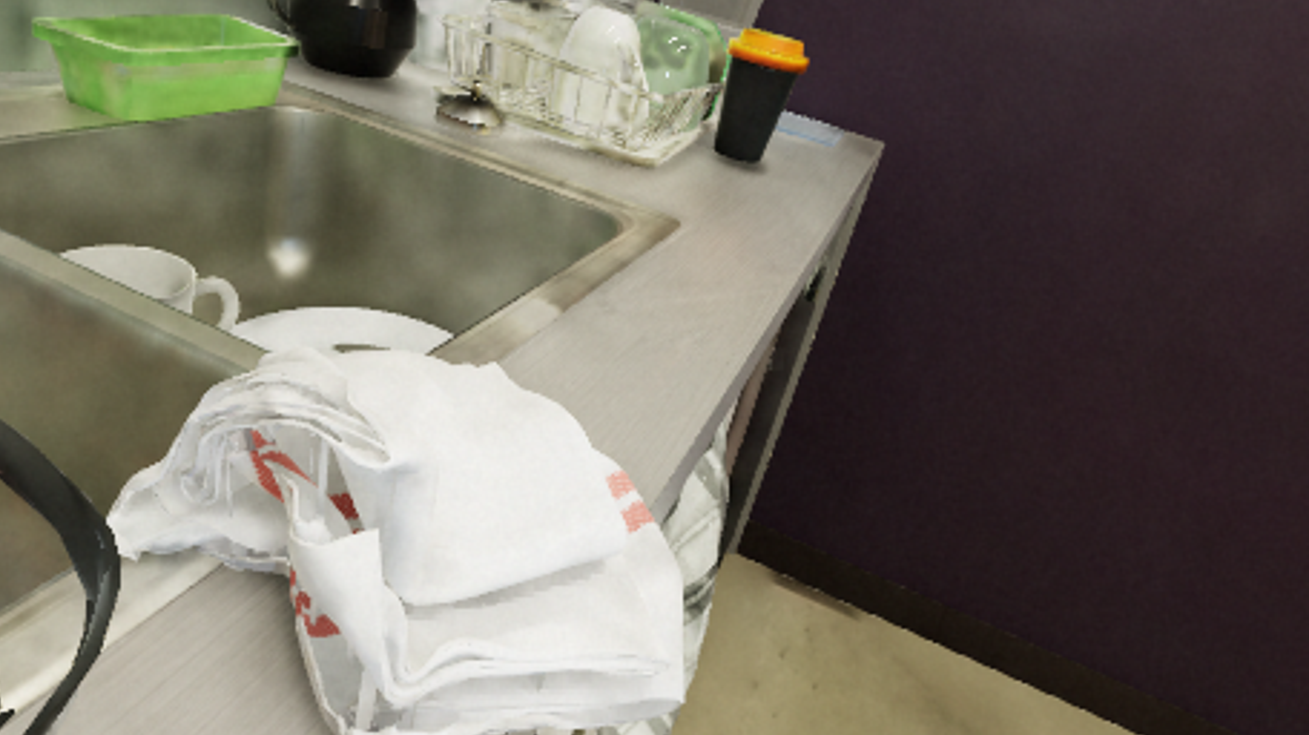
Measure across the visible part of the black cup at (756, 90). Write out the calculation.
True size ≈ 15.5 cm
Endpoints: (733, 160), (775, 34)
Apparent size = √((775 − 733)² + (160 − 34)²) = 133 px
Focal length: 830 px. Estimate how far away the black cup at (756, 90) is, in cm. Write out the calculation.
Depth = focal length × true size ÷ apparent size = 830 × 15.5 ÷ 133 = 96.7 cm
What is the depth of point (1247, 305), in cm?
132.9
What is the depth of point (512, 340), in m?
0.472
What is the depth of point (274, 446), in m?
0.259
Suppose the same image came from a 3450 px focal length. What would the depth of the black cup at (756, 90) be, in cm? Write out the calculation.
Depth = focal length × true size ÷ apparent size = 3450 × 15.5 ÷ 133 = 402.1 cm
